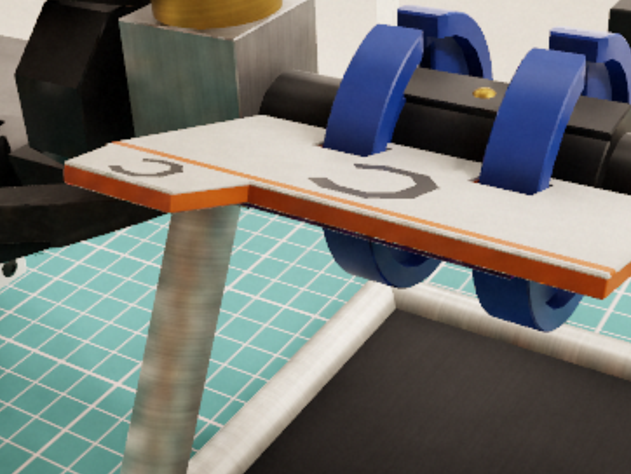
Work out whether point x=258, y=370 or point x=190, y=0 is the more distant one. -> point x=258, y=370
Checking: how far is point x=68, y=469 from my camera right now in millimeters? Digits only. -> 244
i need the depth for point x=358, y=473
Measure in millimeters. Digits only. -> 226
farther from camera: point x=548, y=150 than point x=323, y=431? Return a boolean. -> false
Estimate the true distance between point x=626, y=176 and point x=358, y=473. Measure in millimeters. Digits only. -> 100
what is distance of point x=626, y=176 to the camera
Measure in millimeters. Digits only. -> 154
